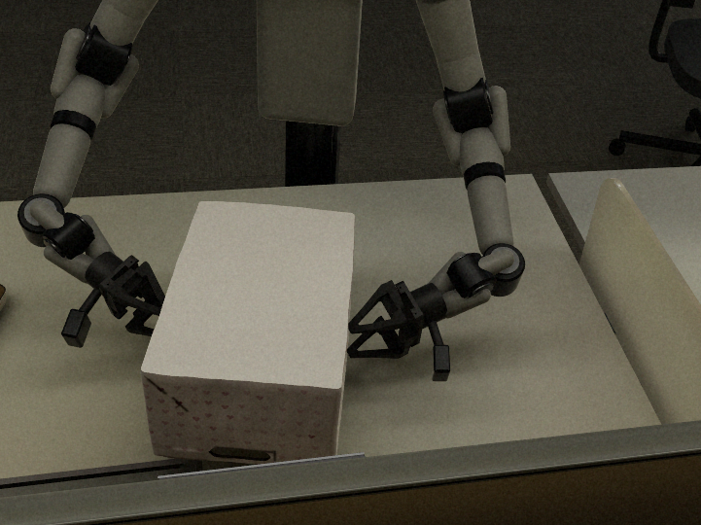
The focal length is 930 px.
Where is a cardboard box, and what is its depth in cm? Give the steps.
Pixel: (237, 368)
Edge pixels: (155, 326), (348, 340)
Apparent size = sqrt((348 - 155)^2 + (340 - 326)^2) = 194 px
Real size ≈ 24.8 cm
Distance from the camera = focal length * real size / apparent size = 930 * 24.8 / 194 = 118.9 cm
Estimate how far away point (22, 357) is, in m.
1.394
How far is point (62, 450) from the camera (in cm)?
127.5
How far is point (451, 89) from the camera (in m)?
1.450
